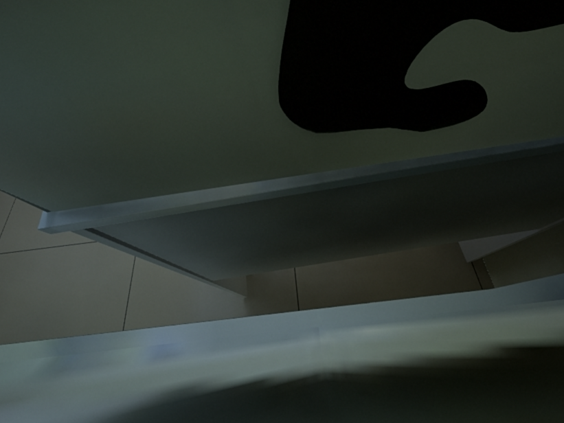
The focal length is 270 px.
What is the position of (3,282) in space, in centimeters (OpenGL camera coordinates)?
(-105.2, -26.7, -107.4)

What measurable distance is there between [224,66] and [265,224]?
22.9cm

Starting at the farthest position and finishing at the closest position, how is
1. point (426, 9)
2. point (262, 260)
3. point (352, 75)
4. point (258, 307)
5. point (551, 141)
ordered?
1. point (258, 307)
2. point (262, 260)
3. point (551, 141)
4. point (352, 75)
5. point (426, 9)

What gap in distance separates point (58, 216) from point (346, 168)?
0.283m

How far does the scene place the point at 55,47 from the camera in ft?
0.409

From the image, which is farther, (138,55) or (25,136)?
(25,136)

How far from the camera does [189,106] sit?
0.163 metres

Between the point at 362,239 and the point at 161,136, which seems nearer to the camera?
the point at 161,136

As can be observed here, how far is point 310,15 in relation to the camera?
11.5 centimetres

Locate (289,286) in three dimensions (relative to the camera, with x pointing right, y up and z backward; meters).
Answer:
(0.030, -0.255, -0.927)

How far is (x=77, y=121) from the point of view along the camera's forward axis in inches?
6.58

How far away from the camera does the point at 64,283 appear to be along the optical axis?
3.409 feet

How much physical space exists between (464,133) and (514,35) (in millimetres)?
87

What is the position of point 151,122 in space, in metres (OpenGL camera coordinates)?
(-0.083, 0.058, -0.173)

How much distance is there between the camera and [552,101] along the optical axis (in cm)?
18.6

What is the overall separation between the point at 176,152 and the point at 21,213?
56.40 inches

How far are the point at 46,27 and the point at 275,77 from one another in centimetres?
10.4

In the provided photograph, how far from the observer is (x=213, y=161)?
0.710ft

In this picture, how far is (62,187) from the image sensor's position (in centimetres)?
23.2

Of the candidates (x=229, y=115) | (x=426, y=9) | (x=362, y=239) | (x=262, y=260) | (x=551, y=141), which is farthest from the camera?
(x=262, y=260)

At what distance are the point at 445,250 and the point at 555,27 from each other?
2.979 feet

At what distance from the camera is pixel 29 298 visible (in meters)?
1.034

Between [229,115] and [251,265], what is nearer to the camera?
[229,115]
